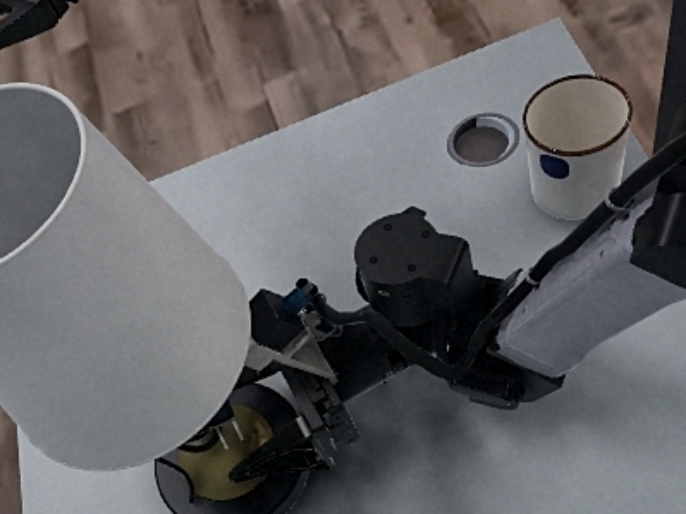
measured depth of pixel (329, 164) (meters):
0.845
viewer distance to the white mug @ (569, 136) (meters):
0.761
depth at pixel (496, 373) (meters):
0.599
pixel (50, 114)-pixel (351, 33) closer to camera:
pixel (50, 114)
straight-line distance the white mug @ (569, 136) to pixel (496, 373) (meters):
0.257
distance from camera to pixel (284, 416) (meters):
0.682
